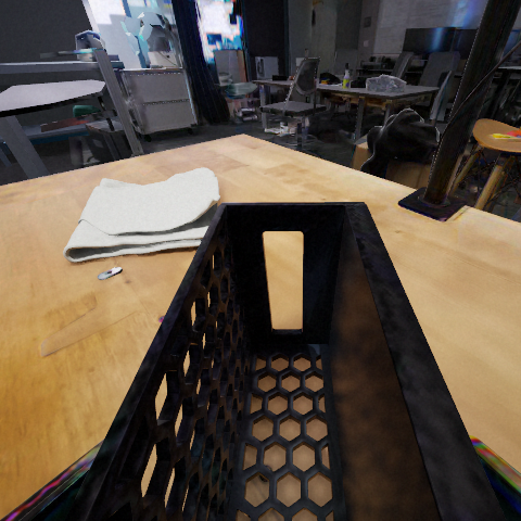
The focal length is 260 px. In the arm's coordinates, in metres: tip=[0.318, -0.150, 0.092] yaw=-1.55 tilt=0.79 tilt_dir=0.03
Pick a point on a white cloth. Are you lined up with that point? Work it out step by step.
White cloth: pixel (111, 217)
Spot straight below the gripper: (295, 506)
Offset right in the picture ≈ -0.247 m
Offset up in the picture ≈ 0.282 m
Picture right, in the arm's axes = (cos(yaw), sin(yaw)) = (cos(-1.55), sin(-1.55)) = (0.021, -1.000)
Picture up, in the arm's axes = (-sin(yaw), cos(yaw)) = (1.000, 0.021)
Move = offset right · picture right + offset up · picture up = -0.247 · (0.021, -1.000) + 0.282 · (1.000, 0.021) = (0.277, 0.253) m
Target = tip + move = (0.318, -0.150) + (0.277, 0.253) = (0.595, 0.103) m
Distance to move = √(0.277² + 0.253²) = 0.375 m
Lined up (within 0.02 m)? 0.375 ≥ 0.02, so no
